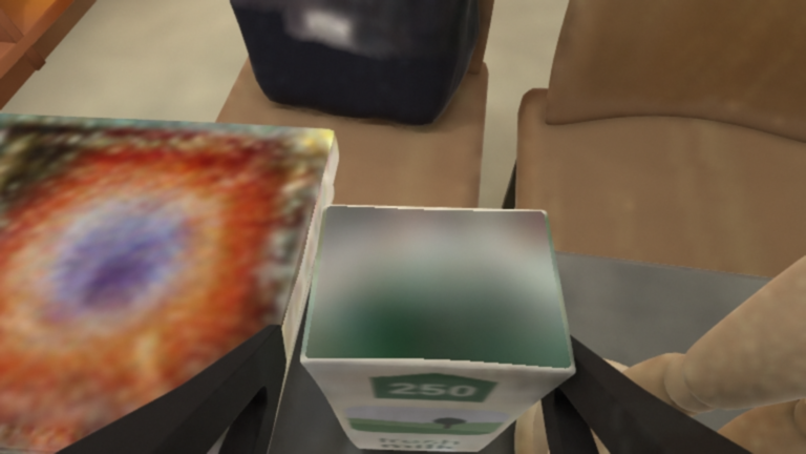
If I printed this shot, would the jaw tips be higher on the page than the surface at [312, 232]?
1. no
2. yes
1.

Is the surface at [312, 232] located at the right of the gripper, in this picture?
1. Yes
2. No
2.

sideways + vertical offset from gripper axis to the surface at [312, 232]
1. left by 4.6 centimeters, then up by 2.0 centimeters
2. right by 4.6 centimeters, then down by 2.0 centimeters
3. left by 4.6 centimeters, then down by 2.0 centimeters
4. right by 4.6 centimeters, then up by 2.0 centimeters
3.

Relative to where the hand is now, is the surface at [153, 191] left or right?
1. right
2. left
2.

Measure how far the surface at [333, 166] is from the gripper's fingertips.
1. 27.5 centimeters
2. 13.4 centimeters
2.

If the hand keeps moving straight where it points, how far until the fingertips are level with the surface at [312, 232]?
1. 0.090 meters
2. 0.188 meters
1.

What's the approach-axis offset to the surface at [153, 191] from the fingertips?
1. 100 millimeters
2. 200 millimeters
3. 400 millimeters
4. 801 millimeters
1.

